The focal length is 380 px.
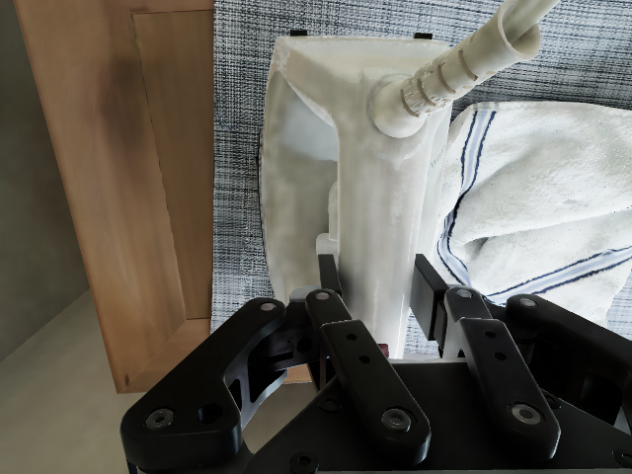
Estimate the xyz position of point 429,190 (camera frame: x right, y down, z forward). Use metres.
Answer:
(0.068, -0.028, 0.226)

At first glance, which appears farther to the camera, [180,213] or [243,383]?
[180,213]

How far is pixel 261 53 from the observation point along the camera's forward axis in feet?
0.94

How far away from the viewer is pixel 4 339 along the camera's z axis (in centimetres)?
57.8

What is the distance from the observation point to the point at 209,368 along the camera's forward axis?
0.09 metres

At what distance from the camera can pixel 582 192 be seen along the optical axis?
11.63 inches

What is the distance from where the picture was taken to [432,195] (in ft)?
0.75

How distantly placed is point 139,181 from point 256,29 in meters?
0.15

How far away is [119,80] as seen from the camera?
28.8 centimetres

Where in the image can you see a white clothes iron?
(361, 112)

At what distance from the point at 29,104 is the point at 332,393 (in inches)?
31.61

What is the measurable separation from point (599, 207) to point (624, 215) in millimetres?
38

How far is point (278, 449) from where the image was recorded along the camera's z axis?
7.1 cm

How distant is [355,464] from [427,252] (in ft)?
0.63

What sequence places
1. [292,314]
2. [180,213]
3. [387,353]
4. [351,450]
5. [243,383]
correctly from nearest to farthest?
[351,450], [243,383], [292,314], [387,353], [180,213]

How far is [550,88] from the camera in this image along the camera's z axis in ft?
0.98

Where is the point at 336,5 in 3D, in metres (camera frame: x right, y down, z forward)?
(0.015, -0.168, 0.275)

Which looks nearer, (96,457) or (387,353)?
(387,353)
